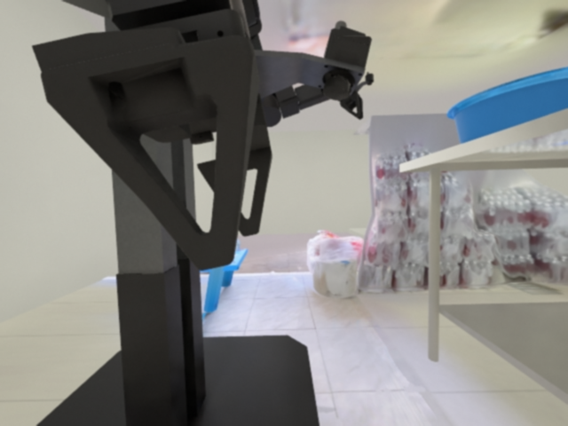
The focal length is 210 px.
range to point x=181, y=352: 402 mm.
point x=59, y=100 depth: 66 mm.
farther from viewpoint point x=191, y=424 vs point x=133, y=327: Point x=191, y=424.
